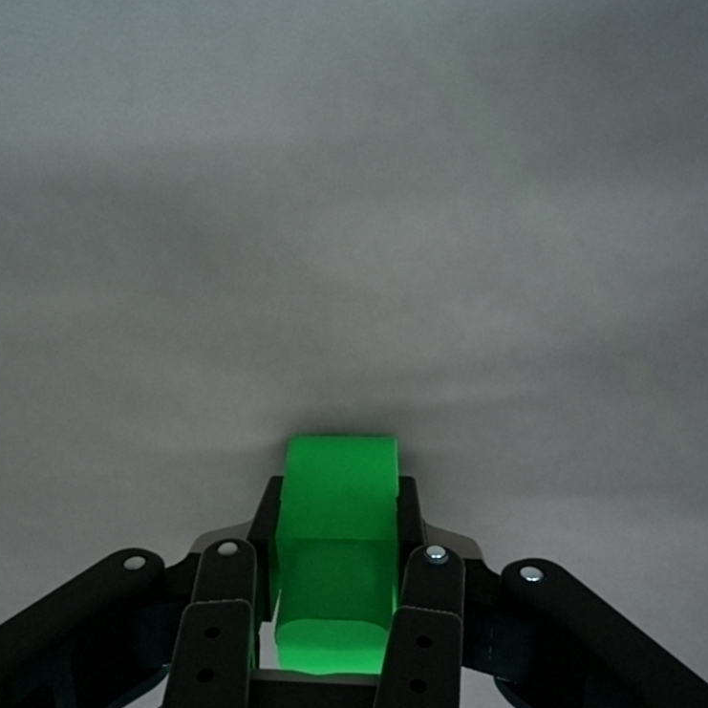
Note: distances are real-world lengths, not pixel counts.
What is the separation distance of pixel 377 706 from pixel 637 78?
0.121 m

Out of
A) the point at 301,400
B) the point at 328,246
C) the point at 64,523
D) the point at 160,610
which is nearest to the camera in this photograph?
the point at 160,610

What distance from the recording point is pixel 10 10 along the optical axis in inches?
4.32

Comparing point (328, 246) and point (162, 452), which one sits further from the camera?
point (162, 452)

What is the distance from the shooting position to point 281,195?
129 millimetres

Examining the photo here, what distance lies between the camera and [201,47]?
0.370 feet

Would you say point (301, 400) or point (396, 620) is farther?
point (301, 400)

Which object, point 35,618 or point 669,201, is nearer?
point 35,618

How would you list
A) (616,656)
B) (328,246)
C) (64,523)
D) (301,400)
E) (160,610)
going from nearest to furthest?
1. (616,656)
2. (160,610)
3. (328,246)
4. (301,400)
5. (64,523)

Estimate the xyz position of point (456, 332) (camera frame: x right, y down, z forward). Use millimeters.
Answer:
(26, -6, 148)

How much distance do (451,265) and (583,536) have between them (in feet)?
0.365

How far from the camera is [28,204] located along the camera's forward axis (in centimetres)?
13.2

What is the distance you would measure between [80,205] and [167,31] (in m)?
0.045

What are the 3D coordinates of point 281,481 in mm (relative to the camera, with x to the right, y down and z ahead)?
(-20, 36, 159)

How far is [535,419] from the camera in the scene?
0.163 meters

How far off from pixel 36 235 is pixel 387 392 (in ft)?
0.321

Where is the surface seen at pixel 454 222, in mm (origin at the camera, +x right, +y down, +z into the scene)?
(23, -30, 131)

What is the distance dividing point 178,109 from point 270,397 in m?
0.078

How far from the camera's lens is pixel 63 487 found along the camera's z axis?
186mm

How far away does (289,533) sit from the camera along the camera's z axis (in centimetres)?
13.9

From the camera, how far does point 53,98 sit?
0.389 feet

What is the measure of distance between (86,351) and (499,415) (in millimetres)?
117

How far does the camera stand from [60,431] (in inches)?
6.76
